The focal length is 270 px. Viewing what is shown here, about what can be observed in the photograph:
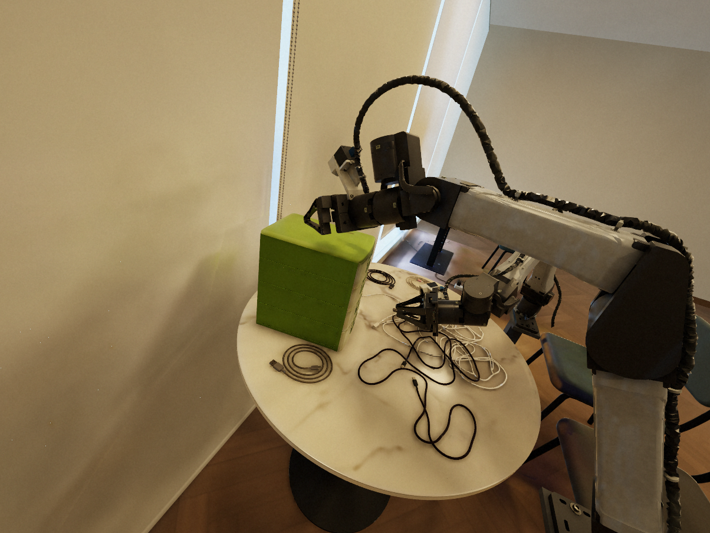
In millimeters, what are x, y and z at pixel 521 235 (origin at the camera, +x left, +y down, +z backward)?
(-188, -35, -307)

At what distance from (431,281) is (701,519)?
1.001m

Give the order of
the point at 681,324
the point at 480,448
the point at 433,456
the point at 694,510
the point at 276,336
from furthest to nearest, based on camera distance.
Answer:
1. the point at 694,510
2. the point at 276,336
3. the point at 480,448
4. the point at 433,456
5. the point at 681,324

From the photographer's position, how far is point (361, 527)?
95.3 cm

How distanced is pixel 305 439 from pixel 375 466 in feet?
0.413

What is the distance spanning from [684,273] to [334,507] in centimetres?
120.1

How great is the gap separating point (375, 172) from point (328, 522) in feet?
3.827

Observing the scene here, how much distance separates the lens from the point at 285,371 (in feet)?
1.884

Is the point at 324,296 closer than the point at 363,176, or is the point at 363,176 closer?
the point at 363,176

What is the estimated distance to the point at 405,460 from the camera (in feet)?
1.547

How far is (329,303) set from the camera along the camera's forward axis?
1.985ft

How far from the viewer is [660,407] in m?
0.257

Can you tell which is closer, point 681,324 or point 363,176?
point 681,324

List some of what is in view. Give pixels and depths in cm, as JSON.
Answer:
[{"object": "long black cable", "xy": [472, 442], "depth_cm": 52.0}, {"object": "grey cable", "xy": [280, 367], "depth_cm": 57.6}]

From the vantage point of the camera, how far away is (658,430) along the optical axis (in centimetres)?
26.4

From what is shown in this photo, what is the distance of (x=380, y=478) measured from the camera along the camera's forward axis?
0.439 meters

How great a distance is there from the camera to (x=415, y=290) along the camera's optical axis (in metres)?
1.002

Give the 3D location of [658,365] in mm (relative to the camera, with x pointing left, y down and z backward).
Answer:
(-270, 87, -238)
